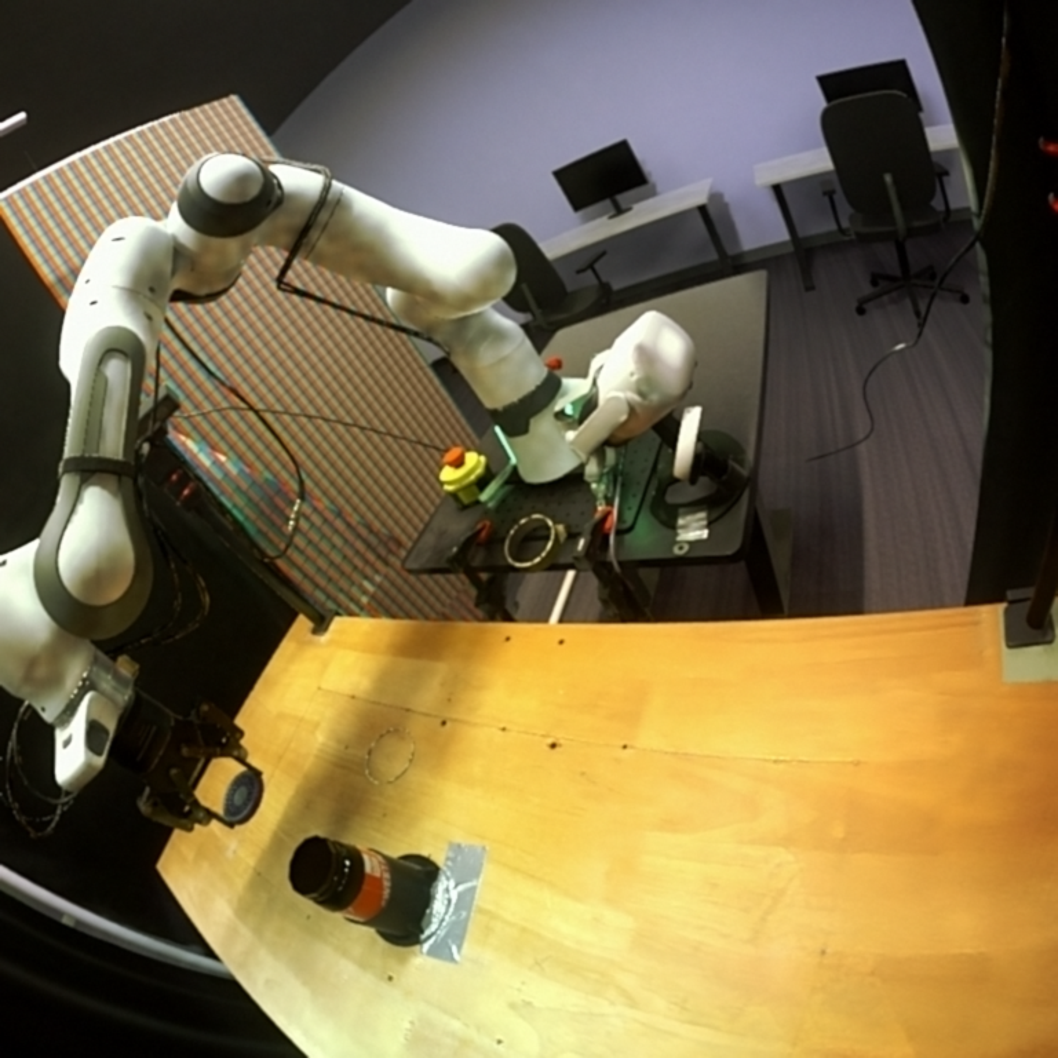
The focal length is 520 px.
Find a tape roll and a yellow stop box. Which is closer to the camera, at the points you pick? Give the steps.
Tape roll: pixel (533, 520), depth ≈ 76.9 cm
Yellow stop box: pixel (456, 475), depth ≈ 92.7 cm
Compare the depths: 76.9 < 92.7
Answer: tape roll
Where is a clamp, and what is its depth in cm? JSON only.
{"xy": [590, 543], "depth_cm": 65.3}
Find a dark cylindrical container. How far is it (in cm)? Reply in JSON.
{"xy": [332, 871], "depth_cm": 34.8}
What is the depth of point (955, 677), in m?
0.323
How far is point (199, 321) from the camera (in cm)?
107.8
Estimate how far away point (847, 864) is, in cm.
27.9
